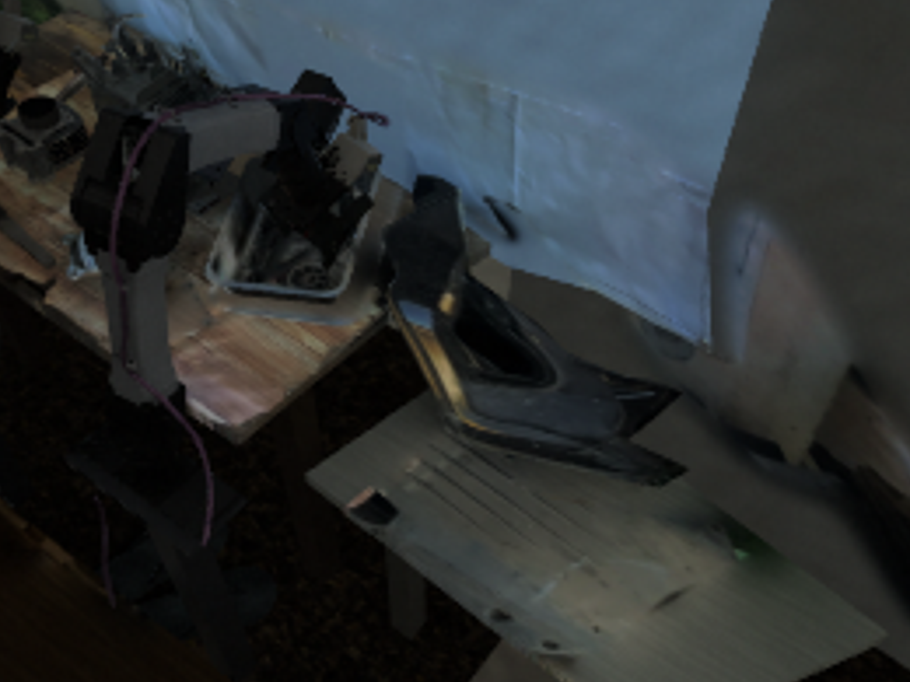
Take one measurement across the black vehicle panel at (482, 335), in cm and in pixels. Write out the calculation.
True size ≈ 51.4 cm
Edge pixels: (385, 246), (644, 485)
Size in the image = √((644 − 385)² + (485 − 246)²) = 352 px
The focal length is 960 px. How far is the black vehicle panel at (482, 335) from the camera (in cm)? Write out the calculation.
Distance from the camera = focal length × true size ÷ size in the image = 960 × 51.4 ÷ 352 = 140.2 cm
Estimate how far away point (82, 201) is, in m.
0.942
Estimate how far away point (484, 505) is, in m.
1.379
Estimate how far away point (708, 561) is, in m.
1.330
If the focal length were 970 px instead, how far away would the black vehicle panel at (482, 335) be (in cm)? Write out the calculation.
Distance from the camera = focal length × true size ÷ size in the image = 970 × 51.4 ÷ 352 = 141.6 cm
